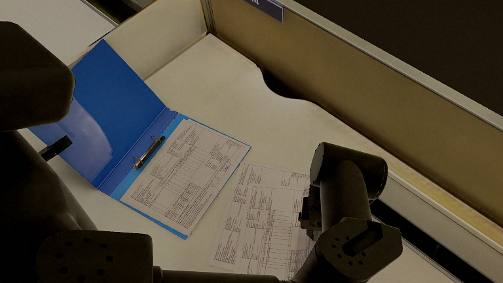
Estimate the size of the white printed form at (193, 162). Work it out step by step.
Physical size ≈ 29.4 cm
Endpoints: (155, 217), (216, 131)
Apparent size = √((216 - 155)² + (217 - 131)²) = 105 px
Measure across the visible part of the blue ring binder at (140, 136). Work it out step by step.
Physical size ≈ 31.1 cm
Endpoints: (100, 191), (164, 104)
Apparent size = √((164 - 100)² + (191 - 104)²) = 108 px
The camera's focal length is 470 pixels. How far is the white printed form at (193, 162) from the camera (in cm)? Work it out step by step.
Distance from the camera = focal length × physical size / apparent size = 470 × 29.4 / 105 = 131.6 cm
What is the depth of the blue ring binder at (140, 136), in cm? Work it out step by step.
Distance from the camera = focal length × physical size / apparent size = 470 × 31.1 / 108 = 135.3 cm
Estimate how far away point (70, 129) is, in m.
1.207
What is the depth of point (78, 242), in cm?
46.4
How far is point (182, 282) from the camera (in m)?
0.502
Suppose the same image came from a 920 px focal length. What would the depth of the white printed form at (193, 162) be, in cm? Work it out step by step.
Distance from the camera = focal length × physical size / apparent size = 920 × 29.4 / 105 = 257.6 cm
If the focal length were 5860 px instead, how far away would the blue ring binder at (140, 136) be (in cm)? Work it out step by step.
Distance from the camera = focal length × physical size / apparent size = 5860 × 31.1 / 108 = 1687.5 cm
